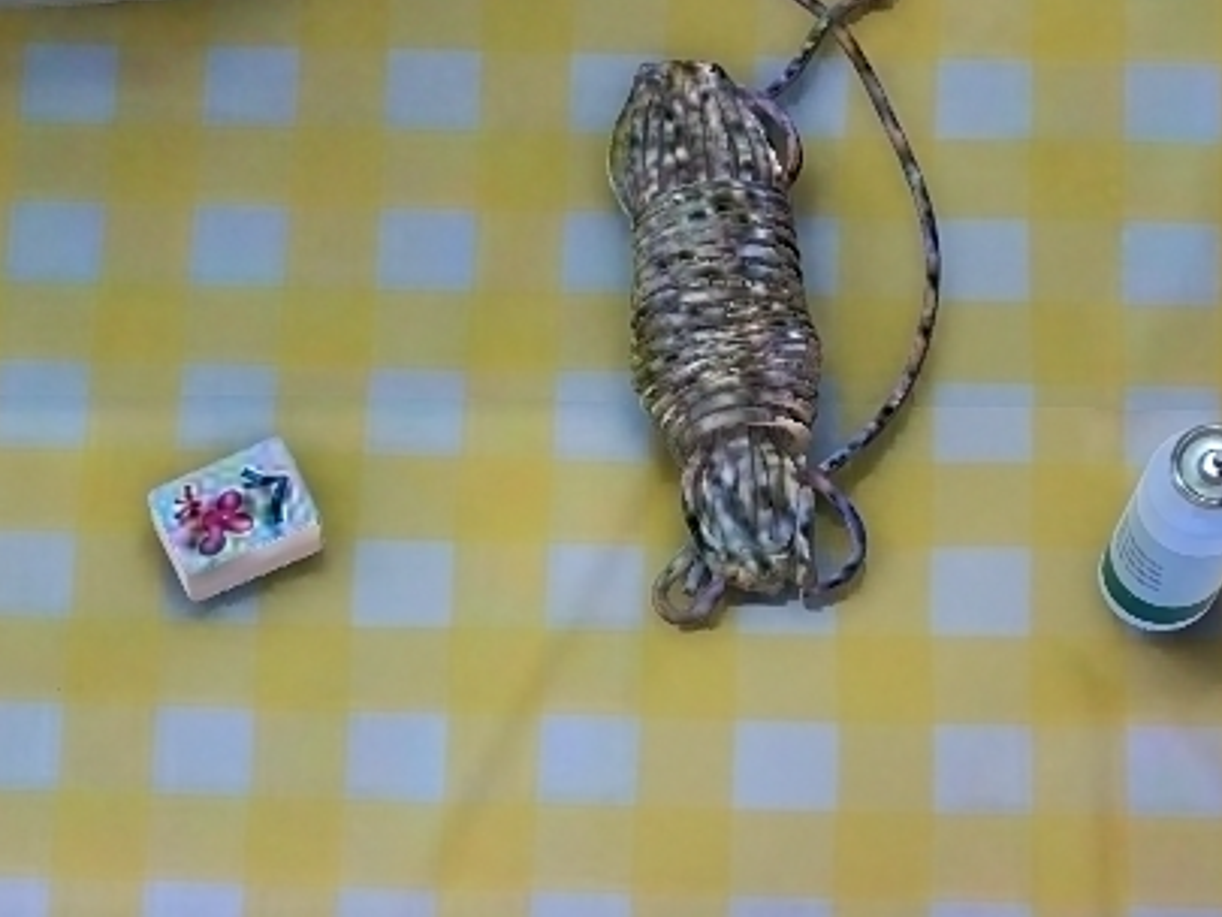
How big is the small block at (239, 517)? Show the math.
Physical size ≈ 4.4 cm
Edge pixels: (166, 550), (307, 488)
Apparent size = √((307 − 166)² + (550 − 488)²) = 154 px
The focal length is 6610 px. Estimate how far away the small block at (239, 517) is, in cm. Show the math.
Depth = focal length × physical size / apparent size = 6610 × 4.4 / 154 = 188.9 cm
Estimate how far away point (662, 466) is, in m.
1.910
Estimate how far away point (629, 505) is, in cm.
190.5
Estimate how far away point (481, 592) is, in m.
1.894
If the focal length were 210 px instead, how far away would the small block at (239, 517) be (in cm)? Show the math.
Depth = focal length × physical size / apparent size = 210 × 4.4 / 154 = 6.0 cm
